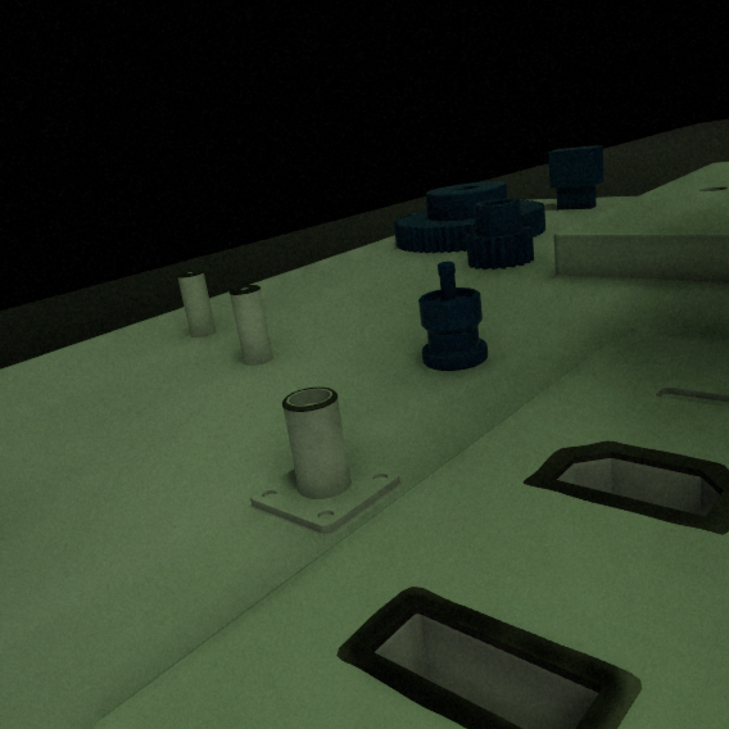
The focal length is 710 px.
- the surface at <205, 548> vs the small blue peg at <457, 321> closest: The surface at <205, 548>
- range to the surface at <100, 506>: 11.9 centimetres
- more distant of the surface at <440, 379> / the surface at <274, 320>: The surface at <274, 320>
- straight-line distance the surface at <719, 194> to the small blue peg at <457, 321>: 13.9 centimetres
- camera depth of the small blue gear at <492, 235>: 24.0 centimetres
